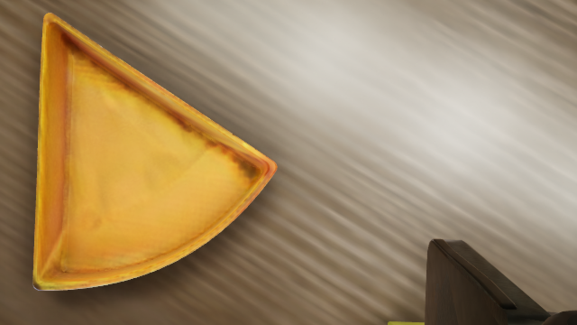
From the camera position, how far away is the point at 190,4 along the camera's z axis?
0.170 meters

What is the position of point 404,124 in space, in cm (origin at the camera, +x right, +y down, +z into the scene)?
(3.3, -1.1, 16.6)

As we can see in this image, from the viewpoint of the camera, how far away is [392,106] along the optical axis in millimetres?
166

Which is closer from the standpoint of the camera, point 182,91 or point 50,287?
point 50,287

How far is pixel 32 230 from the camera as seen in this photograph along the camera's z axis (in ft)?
0.532

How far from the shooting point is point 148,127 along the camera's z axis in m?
0.159

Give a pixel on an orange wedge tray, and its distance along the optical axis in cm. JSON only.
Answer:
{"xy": [163, 193], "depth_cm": 15.7}

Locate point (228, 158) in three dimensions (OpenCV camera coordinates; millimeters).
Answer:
(-16, -1, 158)

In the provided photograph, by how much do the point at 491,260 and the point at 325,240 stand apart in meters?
0.047

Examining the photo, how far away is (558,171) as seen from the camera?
164 mm

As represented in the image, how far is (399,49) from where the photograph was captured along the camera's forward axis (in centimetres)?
16.8

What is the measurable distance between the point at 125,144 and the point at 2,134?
1.49 inches

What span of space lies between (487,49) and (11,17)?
0.138 metres

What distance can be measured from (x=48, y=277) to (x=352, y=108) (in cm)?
9.2

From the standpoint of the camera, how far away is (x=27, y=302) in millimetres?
160

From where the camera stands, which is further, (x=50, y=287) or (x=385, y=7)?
(x=385, y=7)

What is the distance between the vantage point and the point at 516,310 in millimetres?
67
